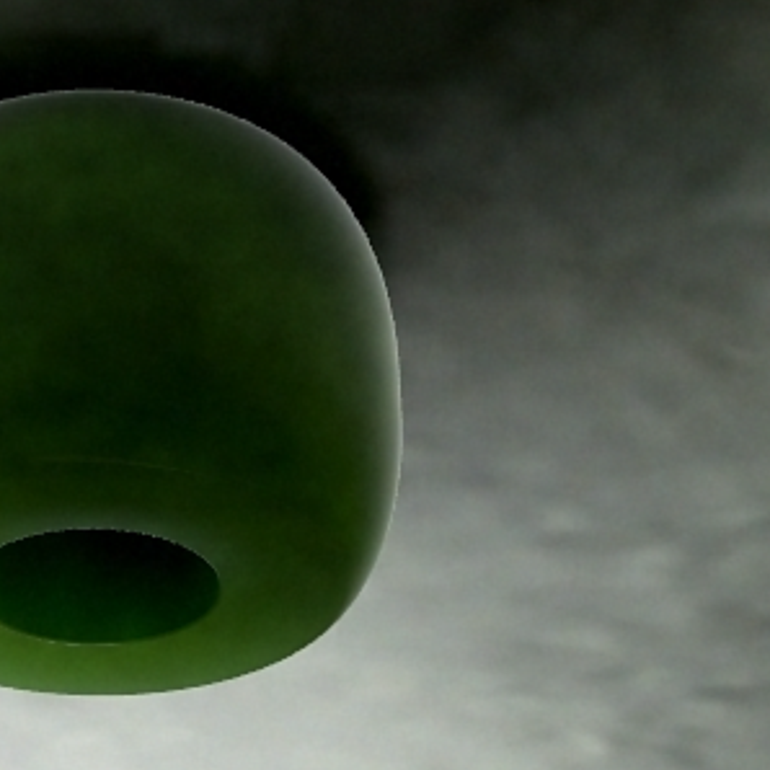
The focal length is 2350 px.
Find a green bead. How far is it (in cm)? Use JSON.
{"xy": [200, 368], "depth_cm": 9.7}
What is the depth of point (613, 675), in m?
0.16
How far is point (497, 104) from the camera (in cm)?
10.8
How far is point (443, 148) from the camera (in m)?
0.11
